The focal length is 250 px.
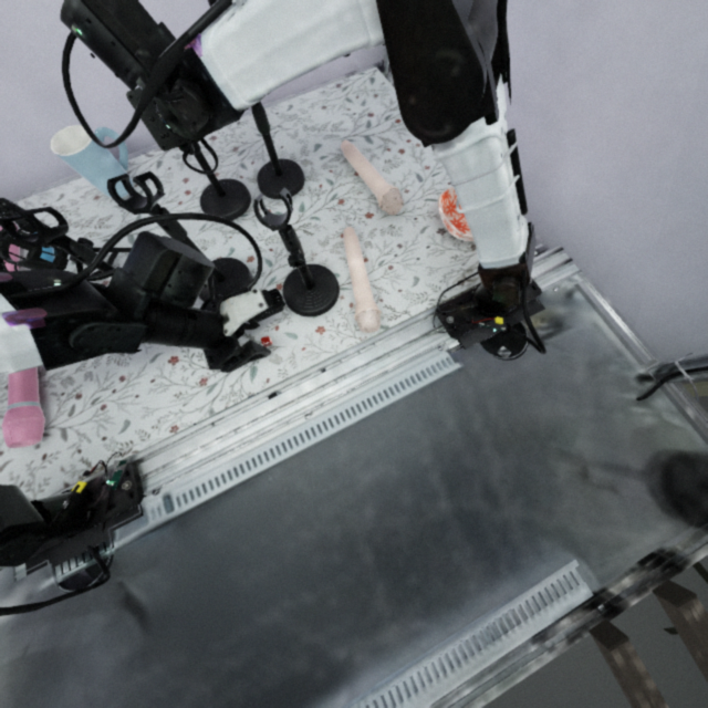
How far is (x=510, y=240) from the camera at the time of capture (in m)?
0.319

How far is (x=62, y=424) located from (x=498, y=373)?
79.6 centimetres

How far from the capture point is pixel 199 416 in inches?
17.97

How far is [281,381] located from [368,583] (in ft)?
1.131

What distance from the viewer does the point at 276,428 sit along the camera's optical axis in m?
0.456

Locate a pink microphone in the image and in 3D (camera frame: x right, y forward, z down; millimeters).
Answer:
(25, 414), at (-558, 431, 103)

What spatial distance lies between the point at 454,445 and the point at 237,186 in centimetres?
70.7

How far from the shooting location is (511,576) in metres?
0.375

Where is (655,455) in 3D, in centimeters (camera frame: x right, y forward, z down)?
(49.2, 41.4, 16.5)

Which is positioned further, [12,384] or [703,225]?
[12,384]

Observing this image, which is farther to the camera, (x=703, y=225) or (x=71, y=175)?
(x=71, y=175)

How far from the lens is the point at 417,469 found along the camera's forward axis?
1.376 ft

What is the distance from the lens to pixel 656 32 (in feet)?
1.033

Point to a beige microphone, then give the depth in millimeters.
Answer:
(379, 188), 540 millimeters

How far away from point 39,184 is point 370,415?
0.984 m

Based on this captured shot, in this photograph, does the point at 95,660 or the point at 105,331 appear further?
the point at 95,660

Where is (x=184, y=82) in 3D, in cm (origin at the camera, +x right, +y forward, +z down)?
(-16.6, 24.8, -26.6)

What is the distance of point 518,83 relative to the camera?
0.477 m

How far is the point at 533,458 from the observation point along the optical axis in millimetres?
418
